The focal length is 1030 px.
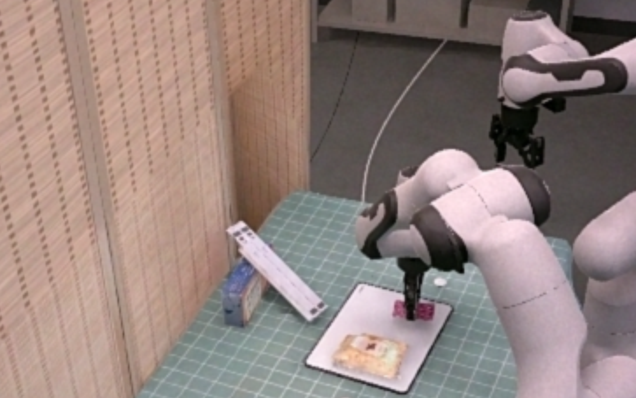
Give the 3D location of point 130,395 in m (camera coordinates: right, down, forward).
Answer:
(-0.368, 0.385, 2.002)

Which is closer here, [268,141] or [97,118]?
[97,118]

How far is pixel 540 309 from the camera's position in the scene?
1.415m

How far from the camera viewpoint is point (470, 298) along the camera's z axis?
2244 millimetres

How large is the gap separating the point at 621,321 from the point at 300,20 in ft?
3.647

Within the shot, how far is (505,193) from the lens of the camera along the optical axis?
4.946 ft

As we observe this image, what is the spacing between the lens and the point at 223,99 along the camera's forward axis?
7.199 feet

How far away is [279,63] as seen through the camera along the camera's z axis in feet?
8.062

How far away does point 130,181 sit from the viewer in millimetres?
1869

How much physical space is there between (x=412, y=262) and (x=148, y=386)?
0.580 meters

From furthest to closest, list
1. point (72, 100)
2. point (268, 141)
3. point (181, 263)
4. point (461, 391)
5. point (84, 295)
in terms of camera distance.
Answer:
1. point (268, 141)
2. point (181, 263)
3. point (461, 391)
4. point (84, 295)
5. point (72, 100)

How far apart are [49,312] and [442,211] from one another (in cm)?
66.1

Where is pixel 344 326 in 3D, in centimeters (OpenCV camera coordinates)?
(5.5, 26.9, 215.8)

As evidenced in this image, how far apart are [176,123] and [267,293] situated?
47.0 centimetres

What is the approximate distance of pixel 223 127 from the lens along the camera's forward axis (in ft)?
7.279

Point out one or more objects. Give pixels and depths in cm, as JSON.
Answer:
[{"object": "long white slab", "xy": [254, 255], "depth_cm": 219.9}, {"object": "beige food bag", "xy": [381, 358], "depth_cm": 203.3}]

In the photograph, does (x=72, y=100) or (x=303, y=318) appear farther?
(x=303, y=318)

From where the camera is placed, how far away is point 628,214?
1.768 meters
